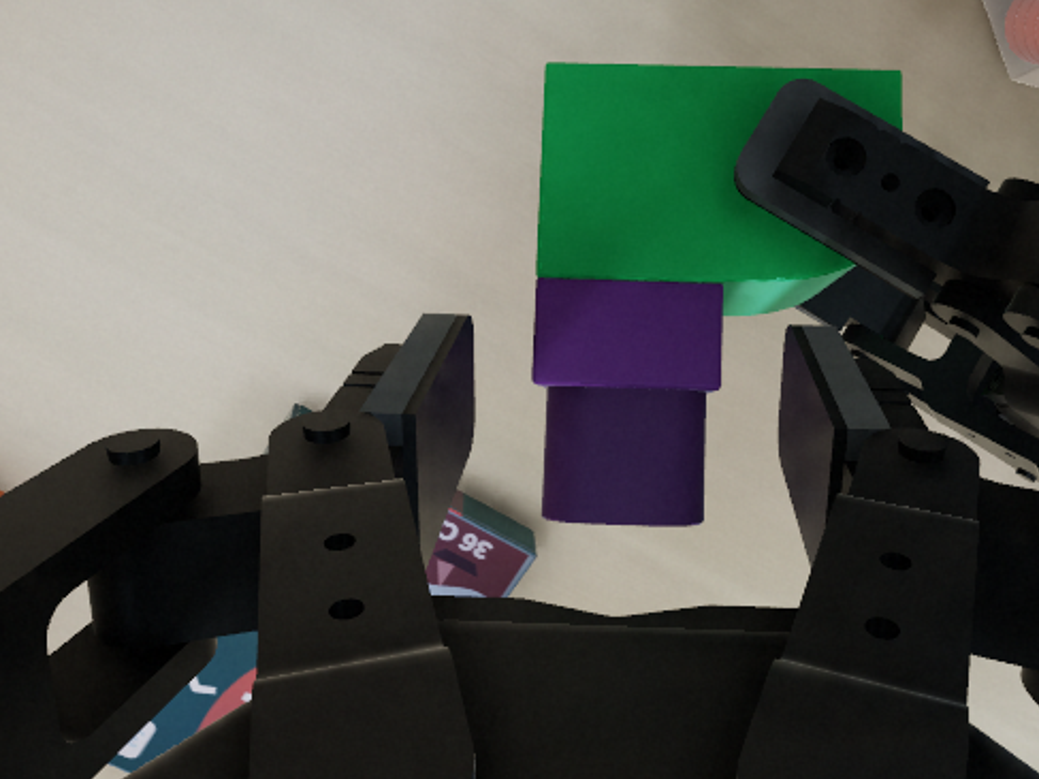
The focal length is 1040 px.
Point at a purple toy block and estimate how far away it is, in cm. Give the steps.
Position in the image: (606, 402)
Endpoints: (621, 524), (629, 280)
Apparent span = √((629 - 621)² + (524 - 280)²) = 244 px
Actual span ≈ 4.0 cm
Depth = focal length · actual span / apparent span = 1040 · 4.0 / 244 = 17.0 cm
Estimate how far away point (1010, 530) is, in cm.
10.5
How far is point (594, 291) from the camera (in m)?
0.176
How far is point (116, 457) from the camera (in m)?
0.103
